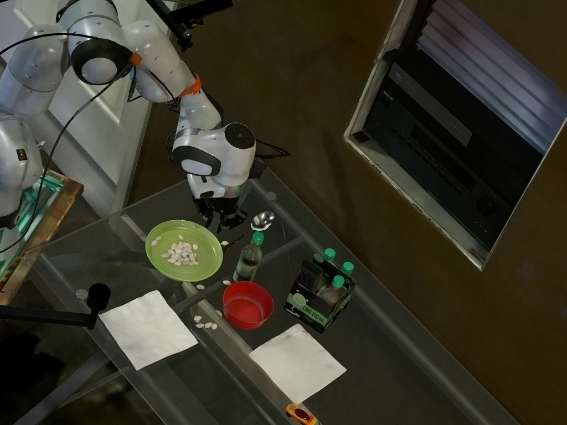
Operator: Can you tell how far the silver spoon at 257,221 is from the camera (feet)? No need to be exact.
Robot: The distance from the camera to the silver spoon at 257,221 is 11ft.
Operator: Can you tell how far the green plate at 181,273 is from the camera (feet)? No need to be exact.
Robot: The distance from the camera to the green plate at 181,273 is 11ft.
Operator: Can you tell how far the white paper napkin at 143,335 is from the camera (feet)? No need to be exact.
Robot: The distance from the camera to the white paper napkin at 143,335 is 10ft.
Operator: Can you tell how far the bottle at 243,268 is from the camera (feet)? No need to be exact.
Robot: The distance from the camera to the bottle at 243,268 is 11ft.
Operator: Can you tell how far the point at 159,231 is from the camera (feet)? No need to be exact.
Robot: The distance from the camera to the point at 159,231 is 11ft.
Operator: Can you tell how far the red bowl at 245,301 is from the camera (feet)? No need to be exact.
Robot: The distance from the camera to the red bowl at 245,301 is 11ft.
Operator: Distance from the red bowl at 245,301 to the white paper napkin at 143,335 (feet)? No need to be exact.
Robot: The real-world distance between the white paper napkin at 143,335 and the red bowl at 245,301 is approximately 1ft.
